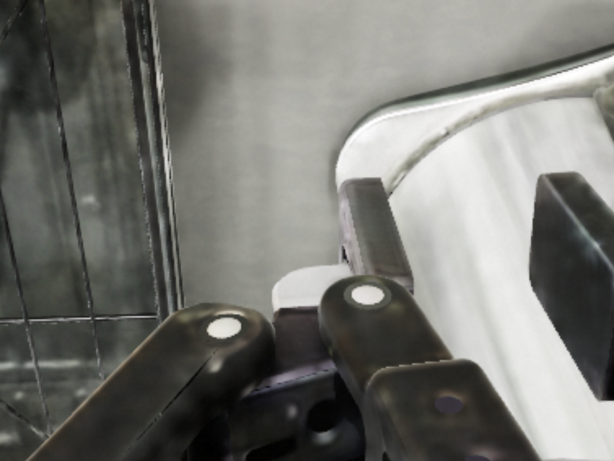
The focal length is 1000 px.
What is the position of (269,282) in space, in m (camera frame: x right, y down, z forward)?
(-0.017, 0.024, 0.460)

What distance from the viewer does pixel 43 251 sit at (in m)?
0.43

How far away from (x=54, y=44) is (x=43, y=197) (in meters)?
0.07

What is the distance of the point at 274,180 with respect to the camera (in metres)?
0.43

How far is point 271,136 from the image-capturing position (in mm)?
417

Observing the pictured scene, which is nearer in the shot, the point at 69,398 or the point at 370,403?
the point at 370,403

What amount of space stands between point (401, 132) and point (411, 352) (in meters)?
0.29

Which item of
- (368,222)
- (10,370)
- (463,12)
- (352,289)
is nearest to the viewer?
(352,289)

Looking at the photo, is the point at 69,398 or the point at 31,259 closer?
the point at 31,259

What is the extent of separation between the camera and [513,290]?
326 millimetres

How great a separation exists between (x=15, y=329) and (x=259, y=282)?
0.368ft

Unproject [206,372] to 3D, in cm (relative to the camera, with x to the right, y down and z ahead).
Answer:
(-1.1, 1.6, 11.2)

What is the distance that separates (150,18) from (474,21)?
175 mm

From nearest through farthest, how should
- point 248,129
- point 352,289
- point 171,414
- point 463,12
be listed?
1. point 171,414
2. point 352,289
3. point 463,12
4. point 248,129

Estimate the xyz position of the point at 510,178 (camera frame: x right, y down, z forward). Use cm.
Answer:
(7.3, -1.9, 36.1)

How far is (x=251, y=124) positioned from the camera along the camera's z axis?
1.358ft

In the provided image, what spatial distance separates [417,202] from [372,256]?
251 millimetres

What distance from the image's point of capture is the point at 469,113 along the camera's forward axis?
0.40 m

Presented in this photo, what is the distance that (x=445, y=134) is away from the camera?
0.40m

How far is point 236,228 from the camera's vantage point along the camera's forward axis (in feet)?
1.45

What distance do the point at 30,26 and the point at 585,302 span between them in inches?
10.93

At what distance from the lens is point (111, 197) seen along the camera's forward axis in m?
0.41

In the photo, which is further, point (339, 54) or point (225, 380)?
point (339, 54)
